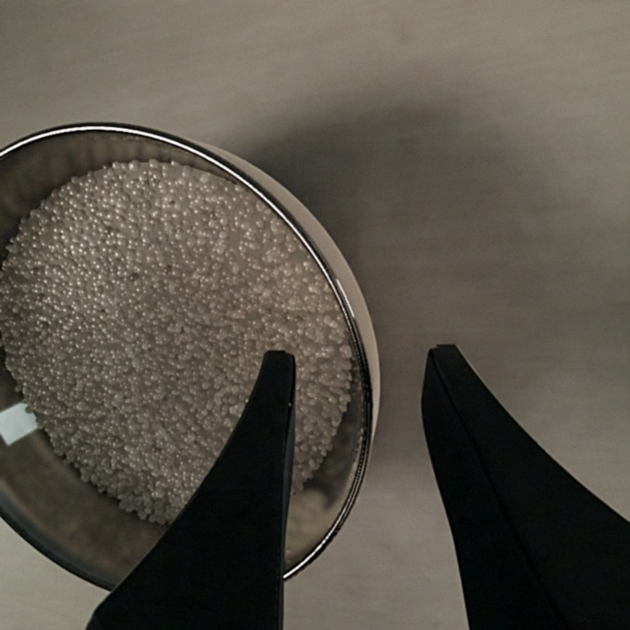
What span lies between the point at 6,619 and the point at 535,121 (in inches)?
14.18

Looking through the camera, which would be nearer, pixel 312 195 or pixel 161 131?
pixel 161 131

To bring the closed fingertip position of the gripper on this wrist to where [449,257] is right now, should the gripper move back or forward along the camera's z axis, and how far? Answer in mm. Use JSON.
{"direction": "forward", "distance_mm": 51}

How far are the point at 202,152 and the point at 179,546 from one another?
8.4 cm

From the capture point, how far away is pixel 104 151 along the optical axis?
0.138 metres

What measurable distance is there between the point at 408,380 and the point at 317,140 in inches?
3.65

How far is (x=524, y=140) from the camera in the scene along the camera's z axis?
15.8 cm

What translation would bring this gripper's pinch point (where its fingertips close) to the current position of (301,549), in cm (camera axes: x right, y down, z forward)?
(-1.5, 5.1, 1.8)

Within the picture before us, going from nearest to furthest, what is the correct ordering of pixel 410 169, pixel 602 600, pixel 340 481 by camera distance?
pixel 602 600 < pixel 340 481 < pixel 410 169

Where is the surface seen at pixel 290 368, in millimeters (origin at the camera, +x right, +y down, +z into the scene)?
(-5, 12, 111)

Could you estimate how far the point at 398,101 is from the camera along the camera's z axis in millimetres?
165

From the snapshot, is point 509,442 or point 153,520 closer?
point 509,442

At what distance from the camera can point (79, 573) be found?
0.161 metres

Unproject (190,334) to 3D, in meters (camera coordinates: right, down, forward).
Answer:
(-0.040, 0.006, 0.163)

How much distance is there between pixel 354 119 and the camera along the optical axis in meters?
0.169

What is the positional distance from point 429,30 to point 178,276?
0.110 meters

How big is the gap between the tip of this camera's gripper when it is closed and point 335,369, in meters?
0.031

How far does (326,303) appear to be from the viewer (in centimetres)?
14.7

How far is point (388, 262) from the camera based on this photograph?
0.178 metres

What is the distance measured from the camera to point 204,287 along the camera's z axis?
0.505ft

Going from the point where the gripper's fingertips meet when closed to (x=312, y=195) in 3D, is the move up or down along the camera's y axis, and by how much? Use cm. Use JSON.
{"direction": "up", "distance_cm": 5.8}

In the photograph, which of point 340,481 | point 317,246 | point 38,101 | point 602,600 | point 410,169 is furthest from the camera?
point 38,101

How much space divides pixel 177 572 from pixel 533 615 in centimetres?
4.7

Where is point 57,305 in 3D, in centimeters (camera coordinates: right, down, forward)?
(-8.5, -0.3, 16.4)

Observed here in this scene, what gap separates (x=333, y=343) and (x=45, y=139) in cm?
9.4

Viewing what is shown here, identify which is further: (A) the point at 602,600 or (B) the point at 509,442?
(B) the point at 509,442

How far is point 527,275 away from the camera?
16.8 cm
